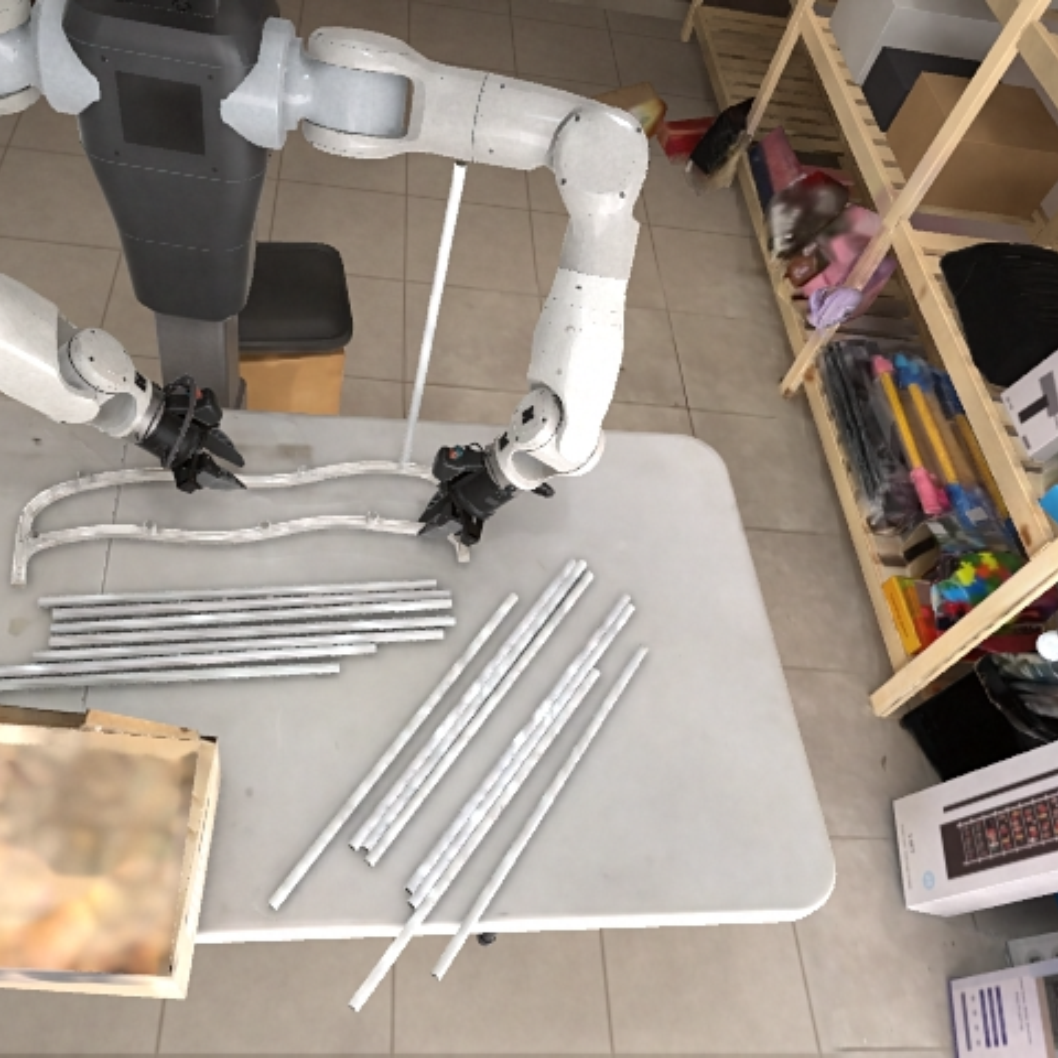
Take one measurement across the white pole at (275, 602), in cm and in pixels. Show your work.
Actual size ≈ 49.3 cm
Opposite edges: (53, 614), (451, 593)
Size in pixels = √((451 - 53)² + (614 - 593)²) = 399 px
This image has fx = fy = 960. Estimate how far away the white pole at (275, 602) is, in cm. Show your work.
Distance from the camera = focal length · actual size / size in pixels = 960 · 49.3 / 399 = 118.6 cm
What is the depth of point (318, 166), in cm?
288.9
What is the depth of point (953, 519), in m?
2.093
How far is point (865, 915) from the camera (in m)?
1.847
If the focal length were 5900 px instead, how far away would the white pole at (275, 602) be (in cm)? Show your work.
Distance from the camera = focal length · actual size / size in pixels = 5900 · 49.3 / 399 = 729.0 cm
